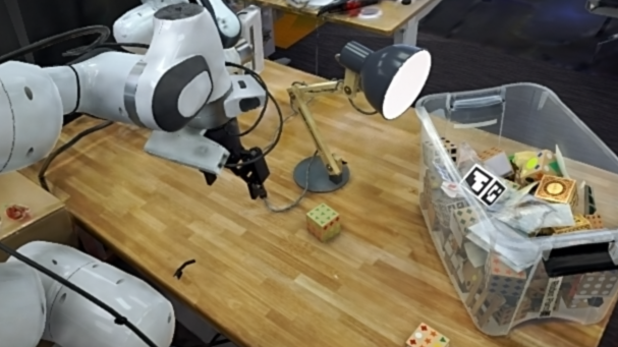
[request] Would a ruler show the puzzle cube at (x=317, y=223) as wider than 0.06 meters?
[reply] Yes.
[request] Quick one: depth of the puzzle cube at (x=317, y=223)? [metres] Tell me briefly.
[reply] Approximately 1.25 meters.
